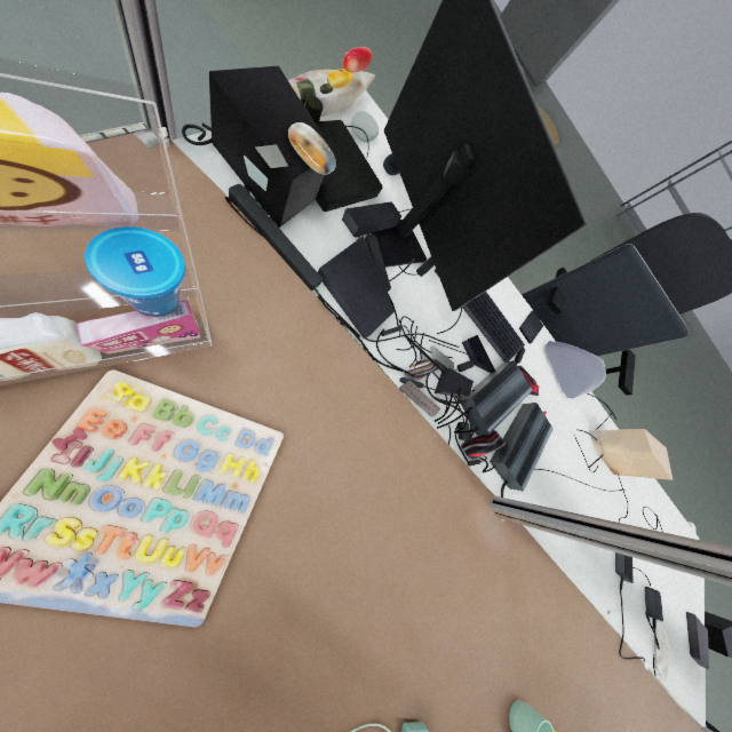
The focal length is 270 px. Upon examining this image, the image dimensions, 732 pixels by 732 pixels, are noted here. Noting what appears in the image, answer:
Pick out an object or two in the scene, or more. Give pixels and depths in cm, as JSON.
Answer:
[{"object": "clear plastic display rack", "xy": [127, 119], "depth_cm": 27.4}, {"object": "colourful alphabet puzzle board", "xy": [132, 506], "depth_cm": 40.1}, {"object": "screen", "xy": [456, 175], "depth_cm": 60.3}]

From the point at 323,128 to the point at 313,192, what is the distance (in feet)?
0.73

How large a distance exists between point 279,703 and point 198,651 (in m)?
0.16

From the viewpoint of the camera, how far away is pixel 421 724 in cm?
51.1

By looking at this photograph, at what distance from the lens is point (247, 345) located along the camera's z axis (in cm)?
53.4

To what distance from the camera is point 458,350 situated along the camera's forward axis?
801mm

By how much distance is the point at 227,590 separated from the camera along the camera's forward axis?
43.6cm

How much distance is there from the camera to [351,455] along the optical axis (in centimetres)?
57.9

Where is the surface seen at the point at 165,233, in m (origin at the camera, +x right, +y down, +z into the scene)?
(-0.377, -0.248, 0.513)

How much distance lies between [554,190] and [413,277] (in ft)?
1.22

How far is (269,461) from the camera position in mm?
497

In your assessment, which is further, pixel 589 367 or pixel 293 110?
pixel 589 367

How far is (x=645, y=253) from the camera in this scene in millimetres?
1195

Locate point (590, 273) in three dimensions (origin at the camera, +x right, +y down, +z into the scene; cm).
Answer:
(91.9, -37.7, 111.8)

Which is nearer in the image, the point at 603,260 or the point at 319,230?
the point at 319,230

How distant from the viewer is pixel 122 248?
0.32 metres

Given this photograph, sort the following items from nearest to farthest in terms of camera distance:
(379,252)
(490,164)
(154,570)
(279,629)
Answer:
(154,570), (279,629), (490,164), (379,252)

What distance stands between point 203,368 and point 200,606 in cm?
36.7
